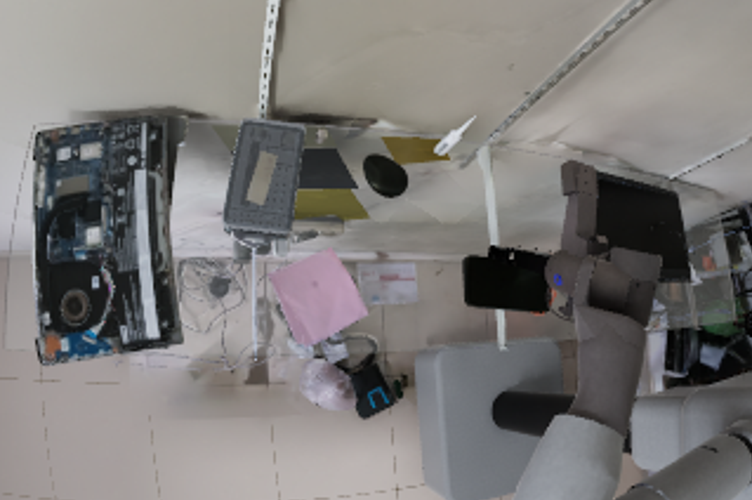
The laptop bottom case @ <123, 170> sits 49cm from the camera.
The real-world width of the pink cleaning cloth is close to 11cm.
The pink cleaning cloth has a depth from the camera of 59cm.
